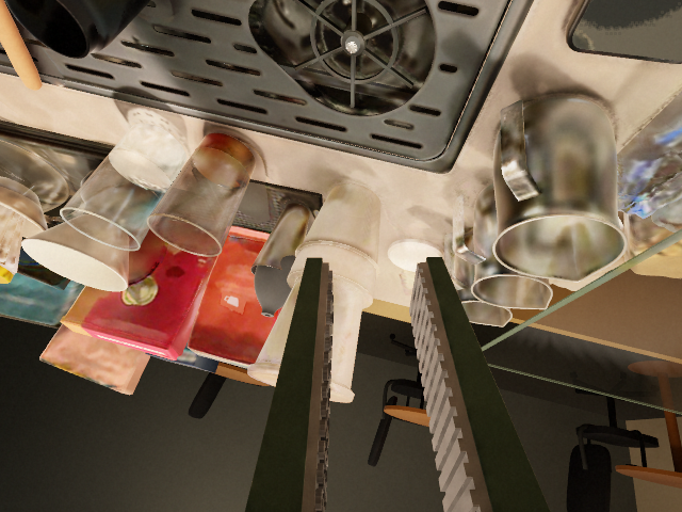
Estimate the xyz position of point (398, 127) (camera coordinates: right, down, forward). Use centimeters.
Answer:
(4.7, -10.5, 28.9)

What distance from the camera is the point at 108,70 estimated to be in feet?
1.03

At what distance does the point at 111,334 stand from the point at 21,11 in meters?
0.35

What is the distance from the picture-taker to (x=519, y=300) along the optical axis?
30.3cm

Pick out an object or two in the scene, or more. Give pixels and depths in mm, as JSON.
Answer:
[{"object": "stainless steel milk pitcher", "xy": [566, 243], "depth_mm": 250}, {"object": "clear tumbler", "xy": [145, 162], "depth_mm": 339}]

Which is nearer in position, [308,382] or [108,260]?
[308,382]

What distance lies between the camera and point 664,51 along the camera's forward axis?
19.1cm

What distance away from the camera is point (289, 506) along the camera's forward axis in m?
0.06

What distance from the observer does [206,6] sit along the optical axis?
24.2 centimetres

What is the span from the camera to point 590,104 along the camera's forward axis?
22.6 centimetres

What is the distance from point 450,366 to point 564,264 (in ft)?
0.70

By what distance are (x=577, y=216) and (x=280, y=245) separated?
0.27 metres

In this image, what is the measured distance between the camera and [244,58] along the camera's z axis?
0.882 feet

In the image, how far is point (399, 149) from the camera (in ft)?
1.01

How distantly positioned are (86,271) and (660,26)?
56.4cm

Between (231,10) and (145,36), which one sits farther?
(145,36)

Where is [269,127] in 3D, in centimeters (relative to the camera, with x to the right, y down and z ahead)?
(-6.5, -11.7, 32.3)

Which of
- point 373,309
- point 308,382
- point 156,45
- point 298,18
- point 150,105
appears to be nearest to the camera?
point 308,382
